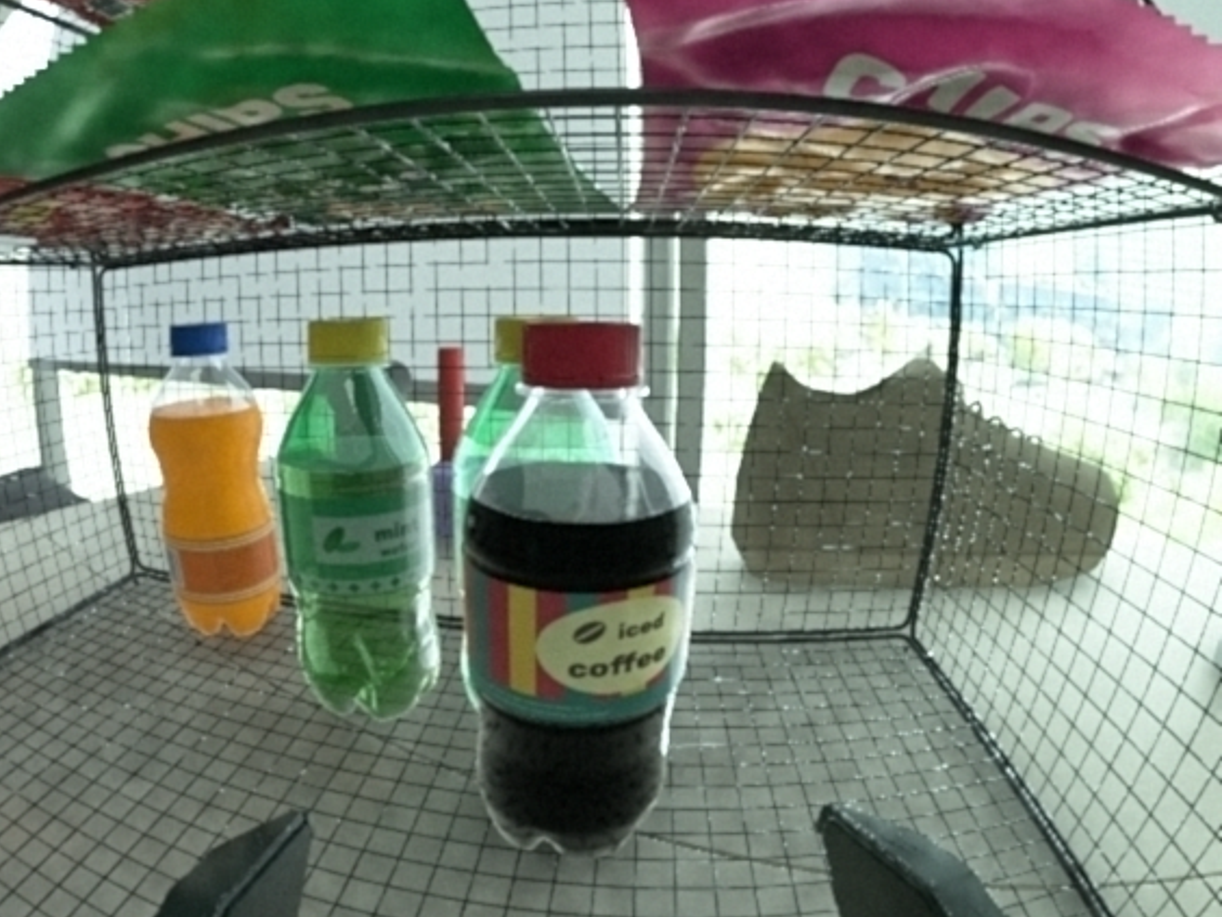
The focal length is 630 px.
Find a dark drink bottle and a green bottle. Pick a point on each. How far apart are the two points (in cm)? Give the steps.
Dark drink bottle: pixel (594, 627), depth ≈ 13.9 cm
Green bottle: pixel (362, 582), depth ≈ 21.8 cm
Difference across the image ≈ 7.7 cm
Depth difference = 21.8 - 13.9 = 7.9 cm
Straight-line distance = √(difference across the image² + depth difference²) = √(7.7² + 7.9²) = 11.0 cm
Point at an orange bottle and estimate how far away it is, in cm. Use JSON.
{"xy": [196, 451], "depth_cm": 26.9}
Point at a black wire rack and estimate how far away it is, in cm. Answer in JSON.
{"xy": [490, 105], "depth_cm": 10.0}
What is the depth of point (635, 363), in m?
0.153
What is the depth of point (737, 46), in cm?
9.6
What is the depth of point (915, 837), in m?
0.061
